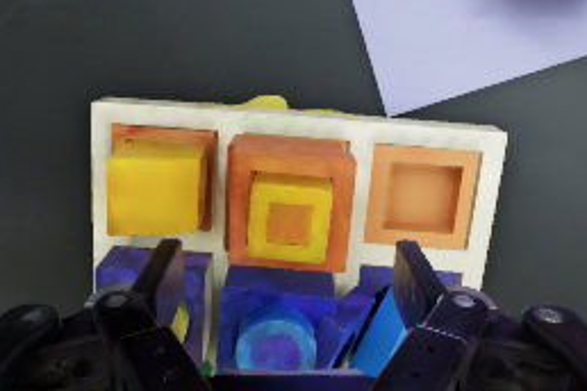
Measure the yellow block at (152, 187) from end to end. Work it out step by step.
Real span ≈ 4.5 cm
Edge pixels: (106, 187), (204, 187)
Span in pixels = 204 − 106 = 98 px
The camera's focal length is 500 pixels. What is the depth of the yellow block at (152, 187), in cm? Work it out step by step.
Depth = focal length × real span ÷ span in pixels = 500 × 4.5 ÷ 98 = 23.0 cm
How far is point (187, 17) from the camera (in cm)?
25.8
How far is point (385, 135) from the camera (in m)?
0.25
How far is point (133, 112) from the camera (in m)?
0.25
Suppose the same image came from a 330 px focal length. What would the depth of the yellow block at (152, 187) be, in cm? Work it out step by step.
Depth = focal length × real span ÷ span in pixels = 330 × 4.5 ÷ 98 = 15.2 cm
